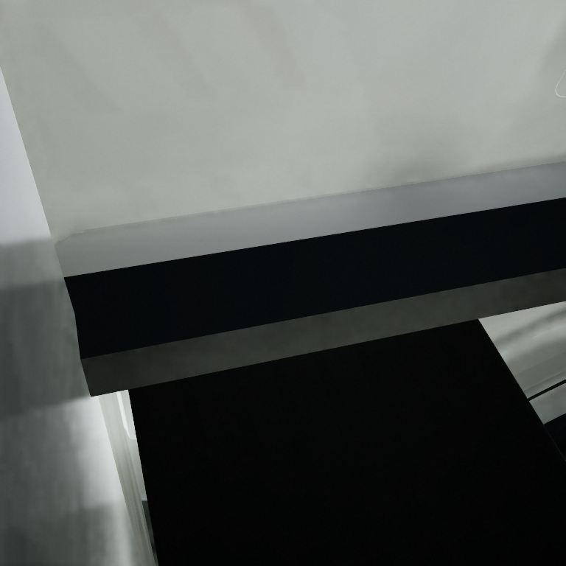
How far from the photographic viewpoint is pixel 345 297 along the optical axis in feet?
0.64

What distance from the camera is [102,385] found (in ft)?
0.61

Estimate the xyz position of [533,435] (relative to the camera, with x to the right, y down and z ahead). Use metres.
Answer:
(0.079, 0.048, 0.212)

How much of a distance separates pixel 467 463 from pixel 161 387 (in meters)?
0.10

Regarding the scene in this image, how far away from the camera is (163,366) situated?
7.42 inches

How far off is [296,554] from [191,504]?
0.03 meters

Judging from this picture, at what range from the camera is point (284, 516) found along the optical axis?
18.9 centimetres

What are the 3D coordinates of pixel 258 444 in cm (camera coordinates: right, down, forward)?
(-0.7, 4.9, 20.3)

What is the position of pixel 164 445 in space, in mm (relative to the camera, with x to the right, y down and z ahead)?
(-35, 49, 201)

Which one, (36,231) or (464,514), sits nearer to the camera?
(36,231)

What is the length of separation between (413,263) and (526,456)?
0.07 metres

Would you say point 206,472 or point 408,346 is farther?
point 408,346

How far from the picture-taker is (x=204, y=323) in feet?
0.61

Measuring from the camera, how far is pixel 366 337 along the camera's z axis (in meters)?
0.21

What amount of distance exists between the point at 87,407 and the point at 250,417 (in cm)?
5.7

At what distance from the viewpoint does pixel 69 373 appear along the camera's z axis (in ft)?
0.45

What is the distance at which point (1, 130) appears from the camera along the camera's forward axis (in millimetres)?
99

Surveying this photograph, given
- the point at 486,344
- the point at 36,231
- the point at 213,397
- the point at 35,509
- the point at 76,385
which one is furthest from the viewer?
the point at 486,344

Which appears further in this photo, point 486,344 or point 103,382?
point 486,344

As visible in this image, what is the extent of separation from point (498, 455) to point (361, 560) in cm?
5.5

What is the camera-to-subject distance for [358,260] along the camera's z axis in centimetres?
20.7

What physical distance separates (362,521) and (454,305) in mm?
70

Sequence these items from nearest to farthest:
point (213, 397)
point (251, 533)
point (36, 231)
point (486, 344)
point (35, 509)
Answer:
1. point (35, 509)
2. point (36, 231)
3. point (251, 533)
4. point (213, 397)
5. point (486, 344)
